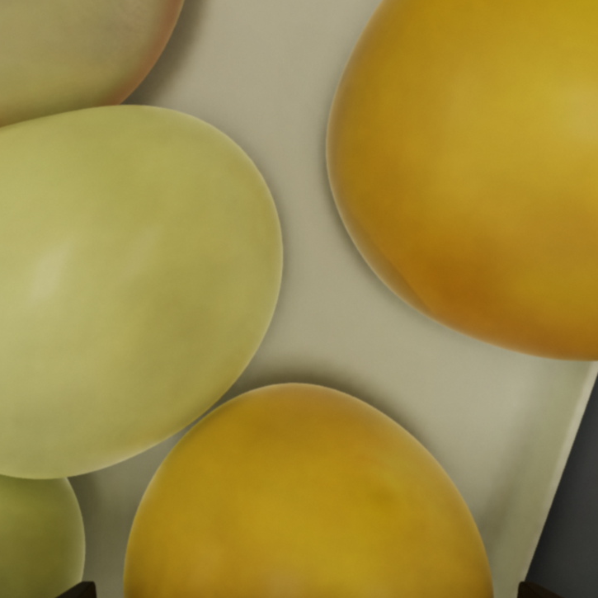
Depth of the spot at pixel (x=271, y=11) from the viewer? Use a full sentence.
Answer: The spot at pixel (x=271, y=11) has a depth from the camera of 0.175 m.
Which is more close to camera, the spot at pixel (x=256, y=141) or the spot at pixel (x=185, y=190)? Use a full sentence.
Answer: Looking at the spot at pixel (x=256, y=141) and the spot at pixel (x=185, y=190), the camera sits closer to the spot at pixel (x=185, y=190).
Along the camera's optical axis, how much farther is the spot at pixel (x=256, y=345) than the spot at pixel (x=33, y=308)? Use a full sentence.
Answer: Measured from the camera, the spot at pixel (x=256, y=345) sits behind the spot at pixel (x=33, y=308) by 0.041 m.
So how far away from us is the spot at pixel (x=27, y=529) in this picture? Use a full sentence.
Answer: The spot at pixel (x=27, y=529) lies at roughly 0.156 m from the camera.
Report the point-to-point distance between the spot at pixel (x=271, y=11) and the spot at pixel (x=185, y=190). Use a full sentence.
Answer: Going straight from the spot at pixel (x=271, y=11) to the spot at pixel (x=185, y=190) covers 0.072 m.
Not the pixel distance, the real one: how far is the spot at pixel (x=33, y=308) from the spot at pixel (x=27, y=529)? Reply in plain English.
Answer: Straight-line distance, the spot at pixel (x=33, y=308) to the spot at pixel (x=27, y=529): 0.067 m.
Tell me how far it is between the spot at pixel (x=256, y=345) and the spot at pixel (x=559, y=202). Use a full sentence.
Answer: The distance of the spot at pixel (x=256, y=345) from the spot at pixel (x=559, y=202) is about 0.069 m.
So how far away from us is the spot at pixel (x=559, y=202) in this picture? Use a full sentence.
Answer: The spot at pixel (x=559, y=202) has a depth from the camera of 0.114 m.
